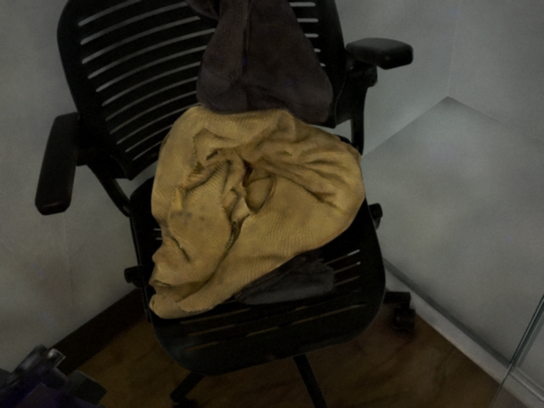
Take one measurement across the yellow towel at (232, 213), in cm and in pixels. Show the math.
Actual size ≈ 39.3 cm
Opposite edges: (151, 211), (355, 217)
Size in the image = √((355 − 151)² + (217 − 211)²) = 204 px
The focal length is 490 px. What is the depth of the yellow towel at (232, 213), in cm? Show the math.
Distance = focal length × actual size / size in the image = 490 × 39.3 / 204 = 94.4 cm
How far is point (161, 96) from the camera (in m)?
0.891
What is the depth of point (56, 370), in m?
0.491
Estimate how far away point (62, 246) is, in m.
1.095
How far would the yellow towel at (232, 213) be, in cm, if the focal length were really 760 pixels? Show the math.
Distance = focal length × actual size / size in the image = 760 × 39.3 / 204 = 146.4 cm
